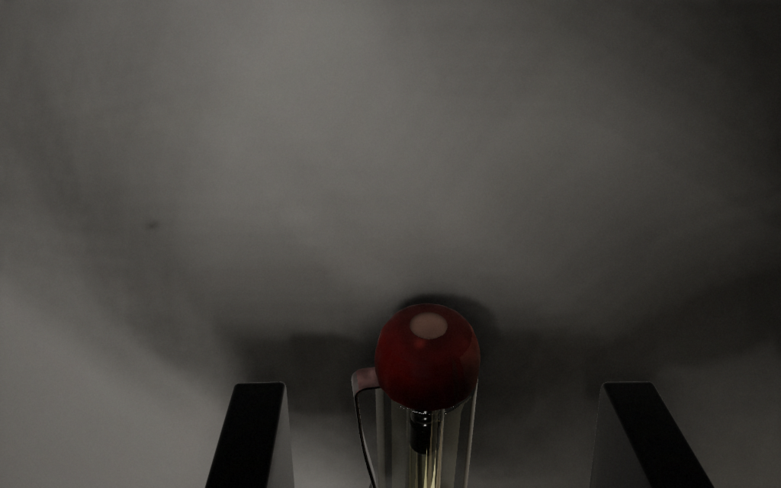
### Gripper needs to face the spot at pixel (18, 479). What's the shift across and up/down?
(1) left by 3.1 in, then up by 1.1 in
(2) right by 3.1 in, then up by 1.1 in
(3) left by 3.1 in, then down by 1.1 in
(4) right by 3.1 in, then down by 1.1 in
3

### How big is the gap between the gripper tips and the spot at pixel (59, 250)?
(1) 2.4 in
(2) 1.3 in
1

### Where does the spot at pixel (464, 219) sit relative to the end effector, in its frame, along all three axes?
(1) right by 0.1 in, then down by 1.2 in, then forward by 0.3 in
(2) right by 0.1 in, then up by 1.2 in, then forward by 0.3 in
2

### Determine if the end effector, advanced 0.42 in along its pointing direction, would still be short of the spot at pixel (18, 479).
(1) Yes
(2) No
1

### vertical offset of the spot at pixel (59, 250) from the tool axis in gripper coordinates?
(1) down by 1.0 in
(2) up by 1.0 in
2

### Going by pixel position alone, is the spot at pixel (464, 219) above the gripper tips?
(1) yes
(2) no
1

